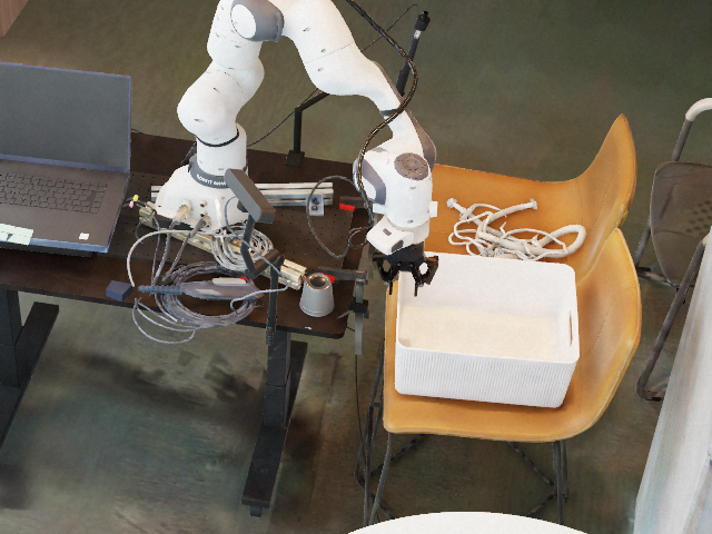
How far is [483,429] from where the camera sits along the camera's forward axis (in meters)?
3.188

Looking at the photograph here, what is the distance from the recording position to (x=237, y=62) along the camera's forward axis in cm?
318.7

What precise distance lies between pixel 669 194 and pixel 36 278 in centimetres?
178.8

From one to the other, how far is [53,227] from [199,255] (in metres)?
0.338

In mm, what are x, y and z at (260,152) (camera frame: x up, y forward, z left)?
(285, 3810, 238)

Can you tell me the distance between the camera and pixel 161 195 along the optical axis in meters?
3.553

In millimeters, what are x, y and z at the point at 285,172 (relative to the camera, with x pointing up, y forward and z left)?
(232, 3758, 174)

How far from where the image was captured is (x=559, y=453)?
10.662 feet

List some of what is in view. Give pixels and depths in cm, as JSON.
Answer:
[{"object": "metal cup", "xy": [317, 304], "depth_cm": 337.3}, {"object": "thick white rope", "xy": [579, 245], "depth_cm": 360.7}, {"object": "white bin", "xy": [496, 326], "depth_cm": 340.8}, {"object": "white cord", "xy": [507, 250], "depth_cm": 358.6}, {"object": "brown leather chair", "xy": [610, 296], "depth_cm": 322.7}]

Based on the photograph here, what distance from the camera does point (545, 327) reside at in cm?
341.4

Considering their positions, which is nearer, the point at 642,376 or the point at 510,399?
the point at 510,399

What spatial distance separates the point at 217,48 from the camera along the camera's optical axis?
10.415 ft

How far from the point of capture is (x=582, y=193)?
146.53 inches

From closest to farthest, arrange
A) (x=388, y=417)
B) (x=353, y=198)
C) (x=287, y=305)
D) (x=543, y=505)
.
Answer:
(x=388, y=417), (x=287, y=305), (x=353, y=198), (x=543, y=505)

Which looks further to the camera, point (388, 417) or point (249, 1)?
point (388, 417)

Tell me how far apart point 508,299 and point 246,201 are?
832 millimetres

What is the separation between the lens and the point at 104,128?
349.7cm

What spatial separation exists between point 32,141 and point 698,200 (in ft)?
5.973
